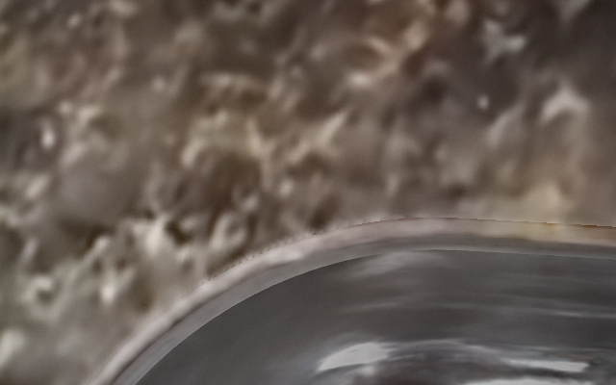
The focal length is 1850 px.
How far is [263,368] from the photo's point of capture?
0.471m

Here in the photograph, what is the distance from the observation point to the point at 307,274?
1.370 ft

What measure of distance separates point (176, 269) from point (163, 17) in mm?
54

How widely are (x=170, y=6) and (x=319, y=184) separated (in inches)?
1.97

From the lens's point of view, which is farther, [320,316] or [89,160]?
[320,316]

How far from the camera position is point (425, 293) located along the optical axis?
451mm

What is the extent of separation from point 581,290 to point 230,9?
0.112 meters

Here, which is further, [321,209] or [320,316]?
[320,316]

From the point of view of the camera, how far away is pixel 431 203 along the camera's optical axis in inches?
14.75

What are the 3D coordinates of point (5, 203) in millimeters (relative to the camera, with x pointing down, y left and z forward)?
(2, 63, 383)

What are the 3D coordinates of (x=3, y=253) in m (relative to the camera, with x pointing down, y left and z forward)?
(0.013, 0.063, 0.381)

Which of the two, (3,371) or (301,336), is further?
(301,336)

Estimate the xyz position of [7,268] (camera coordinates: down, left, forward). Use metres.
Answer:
(0.016, 0.062, 0.381)

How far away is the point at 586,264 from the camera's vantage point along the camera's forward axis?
0.412 m

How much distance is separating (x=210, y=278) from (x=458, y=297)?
9.8 centimetres

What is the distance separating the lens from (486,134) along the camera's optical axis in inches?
14.82

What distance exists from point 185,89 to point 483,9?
64 mm

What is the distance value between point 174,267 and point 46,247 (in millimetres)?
27

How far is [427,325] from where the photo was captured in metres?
0.484

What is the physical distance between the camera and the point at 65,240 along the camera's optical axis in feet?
1.249

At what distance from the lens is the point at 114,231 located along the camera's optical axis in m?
0.380
